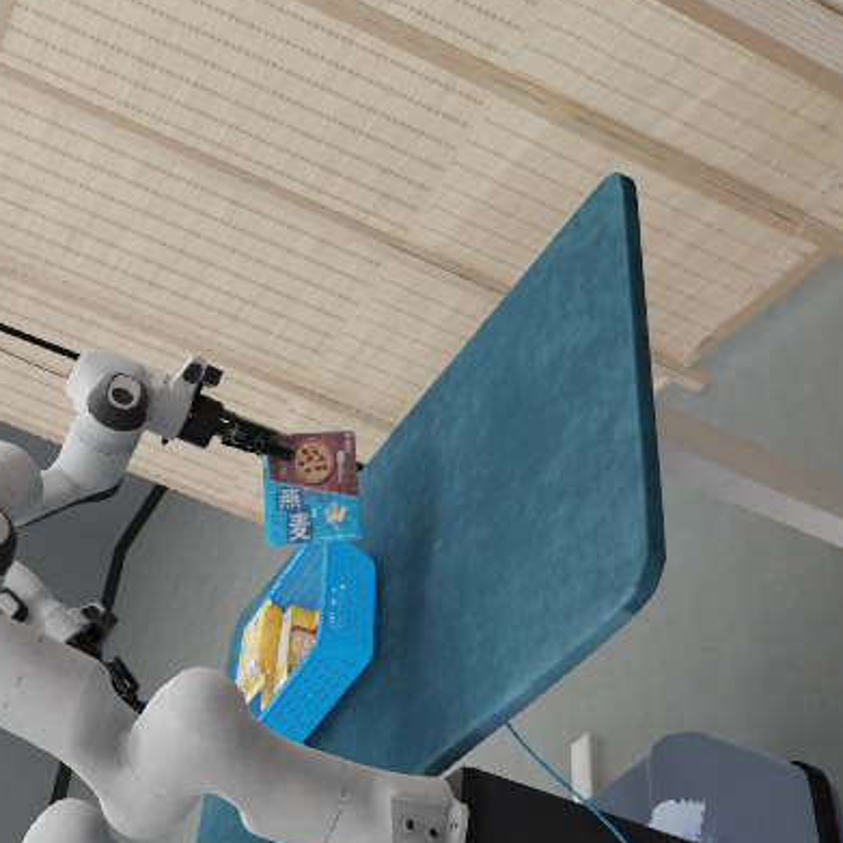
Q1. Exceeds 20 cm in width: the snack box? Format: JSON
A1. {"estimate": false}

Q2. What's the camera's distance to the yellow snack bag at (253,643), in cm? Round it. Format: JSON
A2. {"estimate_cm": 222}

